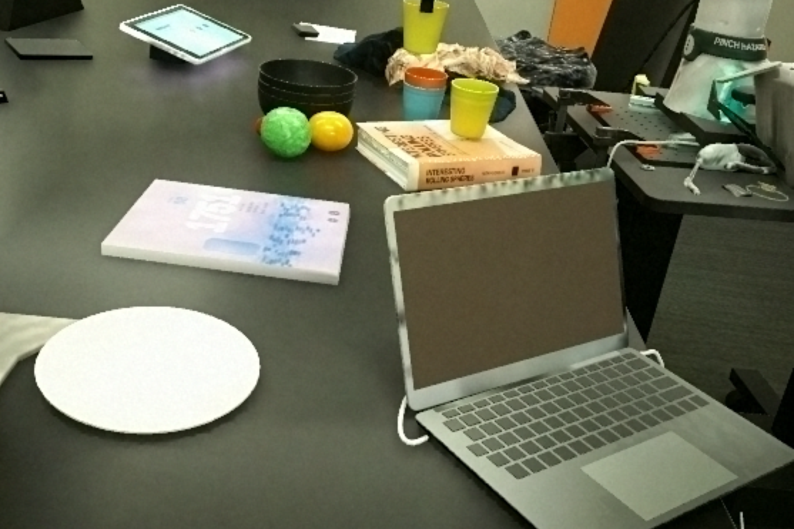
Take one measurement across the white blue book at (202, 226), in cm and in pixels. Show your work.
Actual size ≈ 28.1 cm
Edge pixels: (124, 216), (344, 244)
Size in the image = √((344 - 124)² + (244 - 216)²) = 222 px
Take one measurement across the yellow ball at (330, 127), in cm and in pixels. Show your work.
Actual size ≈ 6.5 cm
Edge pixels: (328, 111), (334, 151)
Size in the image = √((334 - 328)² + (151 - 111)²) = 40 px
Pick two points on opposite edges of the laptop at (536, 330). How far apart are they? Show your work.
Actual size ≈ 34.3 cm
Edge pixels: (445, 189), (663, 526)
Size in the image = √((663 - 445)² + (526 - 189)²) = 401 px
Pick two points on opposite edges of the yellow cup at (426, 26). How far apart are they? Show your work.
Actual size ≈ 6.7 cm
Edge pixels: (403, 26), (442, 26)
Size in the image = 442 - 403 = 39 px
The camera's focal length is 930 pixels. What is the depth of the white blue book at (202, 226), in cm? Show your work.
Distance from the camera = focal length · actual size / size in the image = 930 · 28.1 / 222 = 117.7 cm
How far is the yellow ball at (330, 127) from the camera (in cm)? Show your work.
Distance from the camera = focal length · actual size / size in the image = 930 · 6.5 / 40 = 151.1 cm
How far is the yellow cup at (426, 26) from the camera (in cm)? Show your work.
Distance from the camera = focal length · actual size / size in the image = 930 · 6.7 / 39 = 159.8 cm
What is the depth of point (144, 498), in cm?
73.1
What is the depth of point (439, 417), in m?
0.851
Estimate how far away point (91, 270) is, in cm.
106.2
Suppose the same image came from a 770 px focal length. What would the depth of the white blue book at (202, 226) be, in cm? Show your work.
Distance from the camera = focal length · actual size / size in the image = 770 · 28.1 / 222 = 97.5 cm
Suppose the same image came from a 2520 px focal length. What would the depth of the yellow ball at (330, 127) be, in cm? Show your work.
Distance from the camera = focal length · actual size / size in the image = 2520 · 6.5 / 40 = 409.5 cm
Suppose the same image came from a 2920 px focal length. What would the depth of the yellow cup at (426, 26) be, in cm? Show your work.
Distance from the camera = focal length · actual size / size in the image = 2920 · 6.7 / 39 = 501.6 cm
